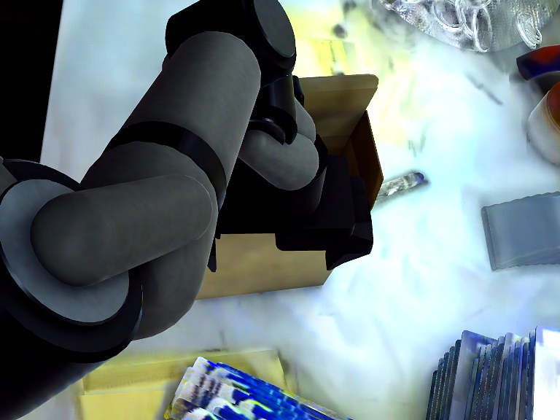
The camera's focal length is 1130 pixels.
The blue pack at (510, 360) has a depth from the camera of 992 mm.
The spot at pixel (241, 232) has a depth from the camera of 800 mm.
The spot at pixel (308, 320) has a depth from the camera of 1164 mm.
The spot at pixel (559, 402) has a depth from the camera of 913 mm.
The spot at pixel (462, 357) has a depth from the camera of 1094 mm.
The spot at pixel (338, 270) has a depth from the camera of 1199 mm.
For the spot at pixel (1, 163) versus the spot at pixel (170, 126), closer to the camera is the spot at pixel (1, 163).
